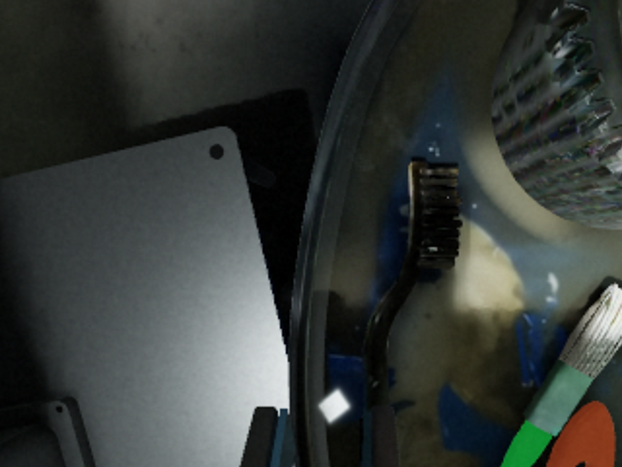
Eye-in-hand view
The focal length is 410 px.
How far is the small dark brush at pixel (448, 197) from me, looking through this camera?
144 mm or so.

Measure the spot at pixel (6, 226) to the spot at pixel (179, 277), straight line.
Best guess: 159 mm.

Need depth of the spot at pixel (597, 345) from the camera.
Its depth is about 130 mm.

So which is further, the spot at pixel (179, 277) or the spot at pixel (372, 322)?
The spot at pixel (179, 277), it's more distant.

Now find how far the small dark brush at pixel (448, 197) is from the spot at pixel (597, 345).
Straight line: 75 mm.

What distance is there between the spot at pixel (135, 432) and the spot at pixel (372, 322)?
I get 325 mm.

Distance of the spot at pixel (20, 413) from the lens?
Its depth is about 379 mm.

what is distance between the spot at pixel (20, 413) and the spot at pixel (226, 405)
Roughly 182 mm.

